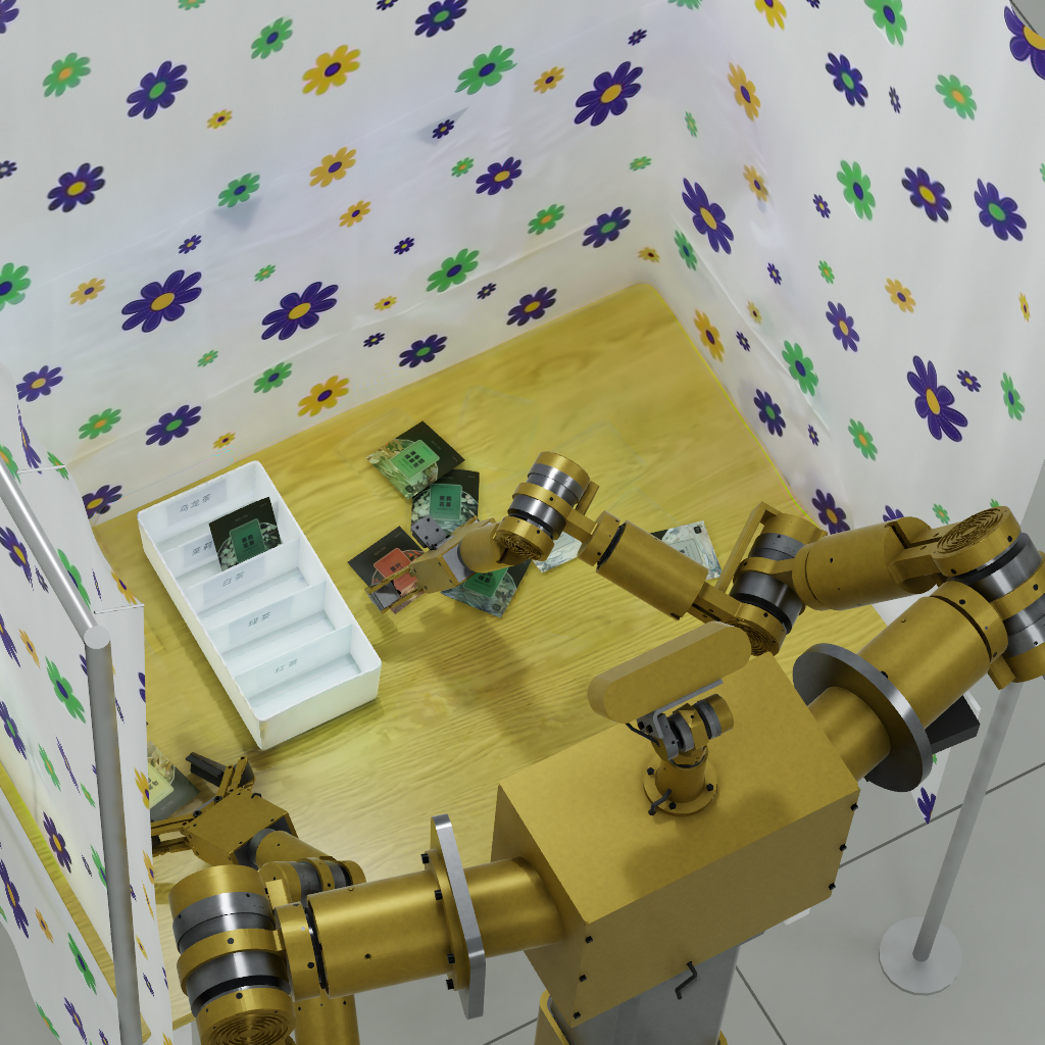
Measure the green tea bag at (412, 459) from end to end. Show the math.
Physical size ~ 8.6 cm
Edges: (387, 478), (443, 439)
Apparent size = sqrt((443 - 387)**2 + (478 - 439)**2) = 68 px
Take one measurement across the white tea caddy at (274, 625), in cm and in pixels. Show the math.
Physical size ~ 32.2 cm
Edges: (193, 487), (329, 720)
Apparent size = sqrt((329 - 193)**2 + (720 - 487)**2) = 270 px
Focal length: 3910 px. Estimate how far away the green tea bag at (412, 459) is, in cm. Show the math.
Distance from the camera = focal length * physical size / apparent size = 3910 * 8.6 / 68 = 494.5 cm
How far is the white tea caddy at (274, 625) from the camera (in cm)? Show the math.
Distance from the camera = focal length * physical size / apparent size = 3910 * 32.2 / 270 = 466.3 cm
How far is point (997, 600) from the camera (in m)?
3.961
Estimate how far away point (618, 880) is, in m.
3.710
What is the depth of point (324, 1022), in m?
4.003
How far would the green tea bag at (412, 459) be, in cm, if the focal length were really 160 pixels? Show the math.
Distance from the camera = focal length * physical size / apparent size = 160 * 8.6 / 68 = 20.2 cm
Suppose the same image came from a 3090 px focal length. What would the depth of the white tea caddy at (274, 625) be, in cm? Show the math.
Distance from the camera = focal length * physical size / apparent size = 3090 * 32.2 / 270 = 368.5 cm
